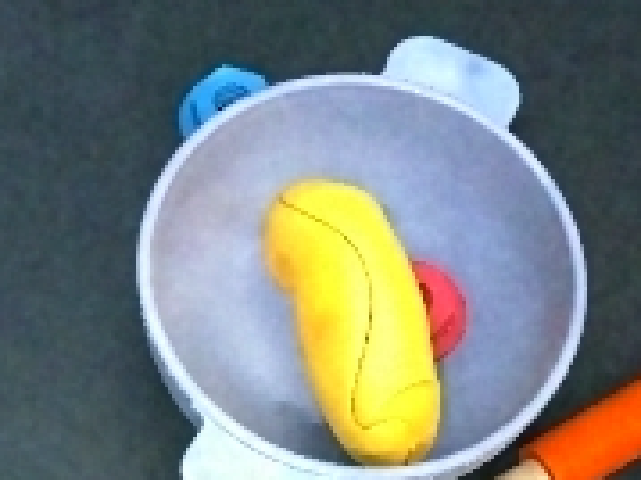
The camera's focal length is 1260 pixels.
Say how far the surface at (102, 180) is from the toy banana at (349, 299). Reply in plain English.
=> The surface at (102, 180) and the toy banana at (349, 299) are 108 millimeters apart.
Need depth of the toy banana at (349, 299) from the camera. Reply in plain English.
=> From the viewpoint of this photo, the toy banana at (349, 299) is 334 millimeters away.
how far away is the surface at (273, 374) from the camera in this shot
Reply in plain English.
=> The photo places the surface at (273, 374) at a depth of 371 millimeters.
